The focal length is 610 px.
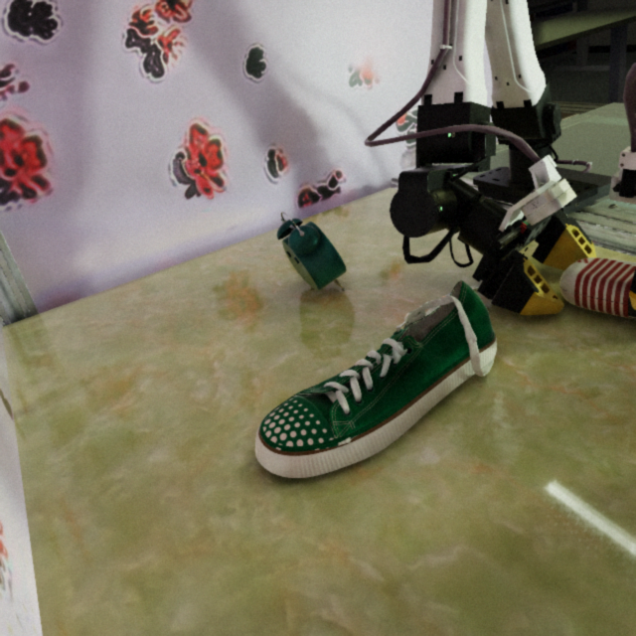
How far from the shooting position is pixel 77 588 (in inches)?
17.43

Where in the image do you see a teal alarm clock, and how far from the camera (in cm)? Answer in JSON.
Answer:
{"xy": [326, 261], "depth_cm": 75.8}

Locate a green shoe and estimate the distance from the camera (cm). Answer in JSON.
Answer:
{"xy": [369, 425], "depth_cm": 50.3}

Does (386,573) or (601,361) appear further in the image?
(601,361)

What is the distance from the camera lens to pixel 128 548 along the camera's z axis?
46.8 cm

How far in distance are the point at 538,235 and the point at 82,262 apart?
27.32 inches

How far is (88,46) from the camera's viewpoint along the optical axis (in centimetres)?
88.2

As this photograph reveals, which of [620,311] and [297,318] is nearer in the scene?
[620,311]

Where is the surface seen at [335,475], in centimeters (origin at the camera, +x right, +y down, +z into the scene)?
(1.4, 12.9, 49.6)

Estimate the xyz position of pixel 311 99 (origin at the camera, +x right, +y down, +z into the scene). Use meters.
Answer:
(-0.011, -0.386, 1.070)

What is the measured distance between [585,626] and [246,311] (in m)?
0.544

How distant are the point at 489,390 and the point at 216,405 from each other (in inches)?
10.60

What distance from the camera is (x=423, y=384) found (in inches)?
21.01

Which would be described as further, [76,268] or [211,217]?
[211,217]

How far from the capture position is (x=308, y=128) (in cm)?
108.6

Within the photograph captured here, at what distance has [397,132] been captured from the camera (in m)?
1.176

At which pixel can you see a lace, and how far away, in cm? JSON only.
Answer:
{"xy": [434, 303], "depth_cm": 57.3}

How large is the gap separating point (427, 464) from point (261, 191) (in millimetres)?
715

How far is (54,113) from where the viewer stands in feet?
2.920

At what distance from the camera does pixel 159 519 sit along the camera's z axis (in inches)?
19.28
